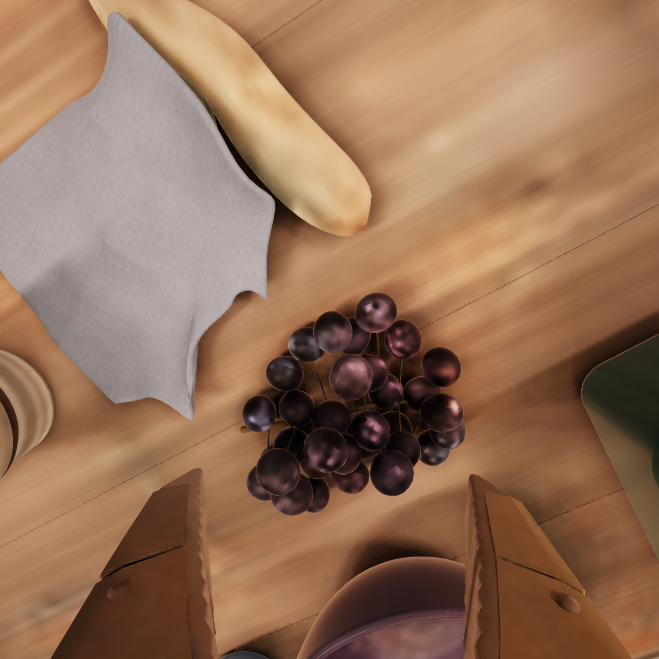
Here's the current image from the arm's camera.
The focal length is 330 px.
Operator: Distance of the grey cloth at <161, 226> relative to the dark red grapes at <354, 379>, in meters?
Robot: 0.111 meters
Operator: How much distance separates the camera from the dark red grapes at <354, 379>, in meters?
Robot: 0.134 meters
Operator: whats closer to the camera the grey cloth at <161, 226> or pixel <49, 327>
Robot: The grey cloth at <161, 226>
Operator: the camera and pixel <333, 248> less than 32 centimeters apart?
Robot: Yes
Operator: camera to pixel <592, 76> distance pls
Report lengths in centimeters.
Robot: 15.2 centimeters
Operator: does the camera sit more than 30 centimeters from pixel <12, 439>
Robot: No
